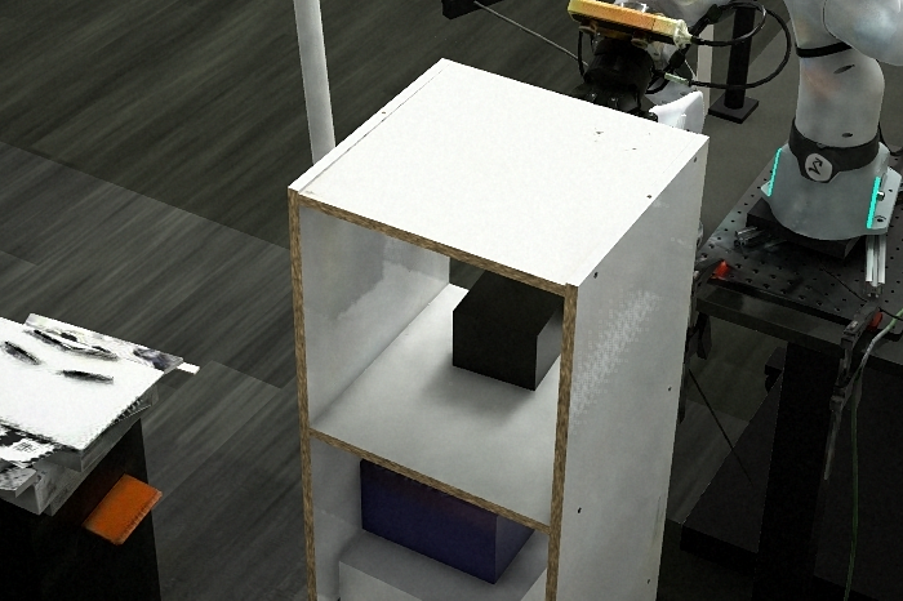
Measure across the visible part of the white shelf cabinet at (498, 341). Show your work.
Actual size ≈ 45.6 cm
Edge pixels: (498, 74), (498, 514)
Apparent size = 514 − 74 = 440 px
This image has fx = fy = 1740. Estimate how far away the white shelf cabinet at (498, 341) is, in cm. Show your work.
Distance = focal length × actual size ÷ apparent size = 1740 × 45.6 ÷ 440 = 180.3 cm
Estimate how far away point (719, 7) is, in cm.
198.3
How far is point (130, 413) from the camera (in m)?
2.541
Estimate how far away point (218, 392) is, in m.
3.574
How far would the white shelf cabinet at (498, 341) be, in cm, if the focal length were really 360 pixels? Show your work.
Distance = focal length × actual size ÷ apparent size = 360 × 45.6 ÷ 440 = 37.3 cm
